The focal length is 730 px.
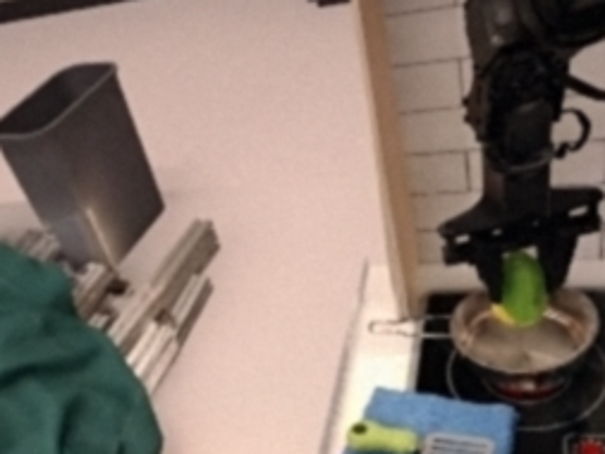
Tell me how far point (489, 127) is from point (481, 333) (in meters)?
0.187

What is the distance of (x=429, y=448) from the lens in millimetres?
476

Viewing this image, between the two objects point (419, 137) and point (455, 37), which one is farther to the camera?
point (419, 137)

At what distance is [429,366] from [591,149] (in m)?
0.195

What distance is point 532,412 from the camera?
0.498 m

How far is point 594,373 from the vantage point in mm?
514

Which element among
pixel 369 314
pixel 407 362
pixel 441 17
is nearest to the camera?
pixel 441 17

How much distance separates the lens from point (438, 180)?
0.599 metres

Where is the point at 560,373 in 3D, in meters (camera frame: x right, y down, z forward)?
(0.173, 0.100, 0.500)

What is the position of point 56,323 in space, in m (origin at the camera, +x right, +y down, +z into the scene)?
(-0.479, 0.188, 1.384)

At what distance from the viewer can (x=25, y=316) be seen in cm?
141.3

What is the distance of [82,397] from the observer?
1.198 metres

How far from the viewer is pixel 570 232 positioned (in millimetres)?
475

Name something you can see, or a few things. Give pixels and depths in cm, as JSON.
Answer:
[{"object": "metal pan", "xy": [558, 354], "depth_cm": 53.3}]

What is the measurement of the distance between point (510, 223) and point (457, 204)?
0.142 m

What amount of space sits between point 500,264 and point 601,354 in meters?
0.116

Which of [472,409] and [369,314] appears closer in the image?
[472,409]

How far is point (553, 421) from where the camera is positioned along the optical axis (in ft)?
1.601
